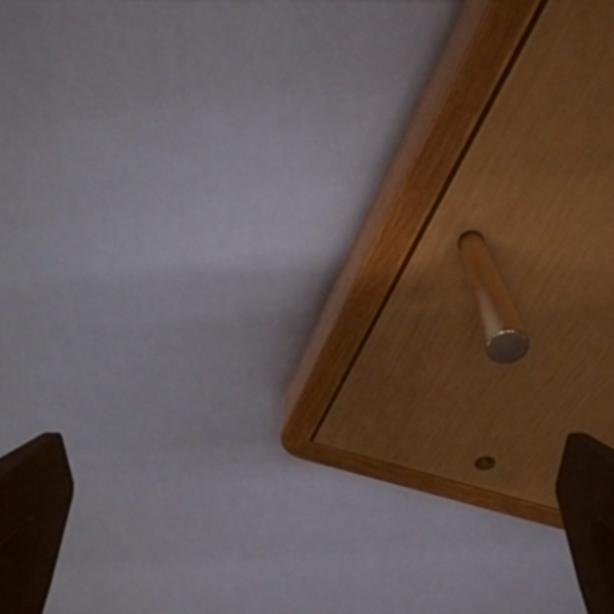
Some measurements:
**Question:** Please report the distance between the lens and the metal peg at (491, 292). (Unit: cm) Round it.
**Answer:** It's about 12 centimetres away.

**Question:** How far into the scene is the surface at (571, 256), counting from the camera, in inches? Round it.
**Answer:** Its depth is about 6 inches.

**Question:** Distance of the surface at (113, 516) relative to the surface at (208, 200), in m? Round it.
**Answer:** Straight line: 0.15 metres.

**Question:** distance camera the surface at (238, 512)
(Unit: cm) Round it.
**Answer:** I'd estimate 24 centimetres.

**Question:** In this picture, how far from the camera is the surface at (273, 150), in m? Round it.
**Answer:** 0.16 metres, roughly.

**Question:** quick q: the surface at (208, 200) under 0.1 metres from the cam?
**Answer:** no

